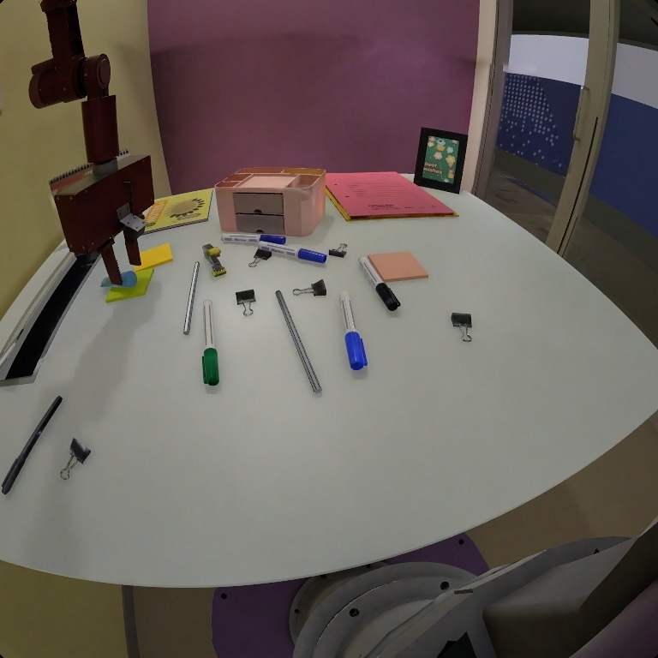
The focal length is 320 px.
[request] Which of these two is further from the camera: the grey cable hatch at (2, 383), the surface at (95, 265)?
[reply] the surface at (95, 265)
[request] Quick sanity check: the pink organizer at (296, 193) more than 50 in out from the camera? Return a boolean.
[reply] false
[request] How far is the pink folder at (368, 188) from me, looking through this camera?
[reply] about 29.8 in
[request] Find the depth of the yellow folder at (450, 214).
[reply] about 26.0 in
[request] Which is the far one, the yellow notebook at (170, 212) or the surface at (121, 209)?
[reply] the yellow notebook at (170, 212)
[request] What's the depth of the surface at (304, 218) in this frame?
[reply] about 21.4 in
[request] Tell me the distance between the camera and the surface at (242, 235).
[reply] about 21.5 in
